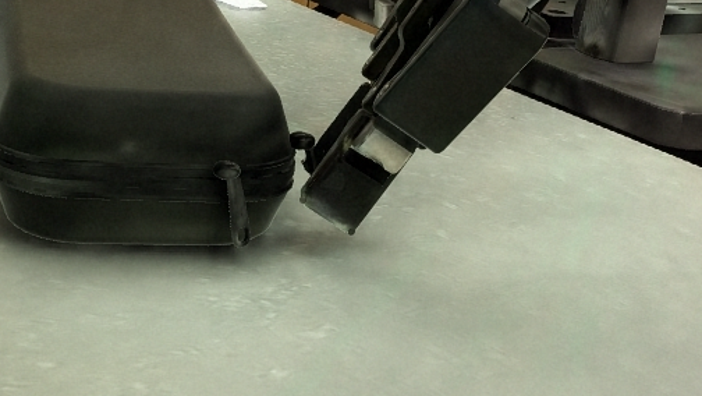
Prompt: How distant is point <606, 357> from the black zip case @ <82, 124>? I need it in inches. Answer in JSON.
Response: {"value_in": 7.3}

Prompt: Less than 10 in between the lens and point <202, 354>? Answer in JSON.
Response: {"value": false}

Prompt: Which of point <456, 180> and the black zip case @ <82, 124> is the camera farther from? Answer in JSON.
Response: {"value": "point <456, 180>"}

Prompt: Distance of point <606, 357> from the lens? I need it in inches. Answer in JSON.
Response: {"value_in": 19.8}

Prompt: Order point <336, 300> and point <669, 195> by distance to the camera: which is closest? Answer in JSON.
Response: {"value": "point <336, 300>"}

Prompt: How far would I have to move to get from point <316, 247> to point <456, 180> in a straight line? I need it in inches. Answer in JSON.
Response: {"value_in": 4.5}

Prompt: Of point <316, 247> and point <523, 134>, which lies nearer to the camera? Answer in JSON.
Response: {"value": "point <316, 247>"}

